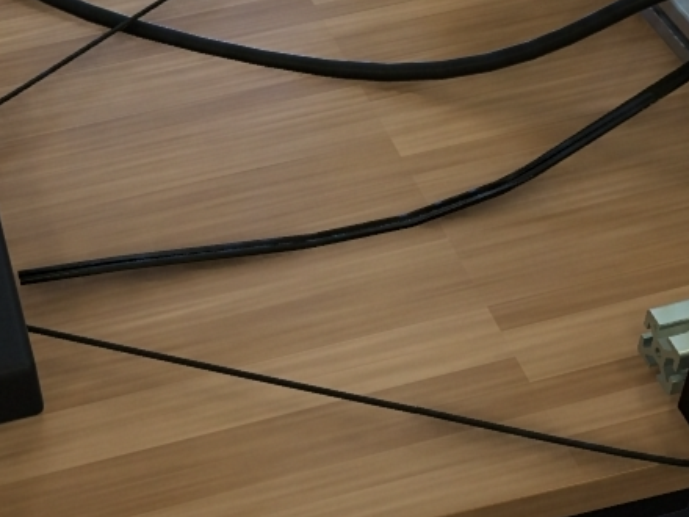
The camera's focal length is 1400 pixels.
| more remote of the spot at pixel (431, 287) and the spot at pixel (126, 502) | spot at pixel (431, 287) |
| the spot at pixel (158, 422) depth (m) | 0.815 |
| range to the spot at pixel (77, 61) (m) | 1.049 |
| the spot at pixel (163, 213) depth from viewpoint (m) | 0.936 |
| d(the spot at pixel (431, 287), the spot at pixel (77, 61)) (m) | 0.344 |
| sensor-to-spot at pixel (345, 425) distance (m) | 0.818 |
